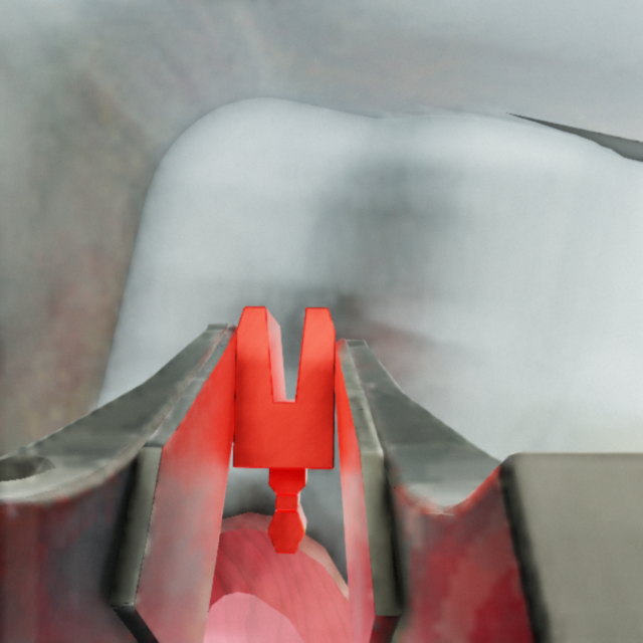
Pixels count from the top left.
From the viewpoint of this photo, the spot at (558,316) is 0.181 m away.
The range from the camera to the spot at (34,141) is 0.135 m.
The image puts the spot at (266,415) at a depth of 0.138 m.
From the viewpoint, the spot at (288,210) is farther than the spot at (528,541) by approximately 0.174 m.
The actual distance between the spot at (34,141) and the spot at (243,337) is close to 0.056 m.
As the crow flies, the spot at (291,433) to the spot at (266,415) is 0.006 m.
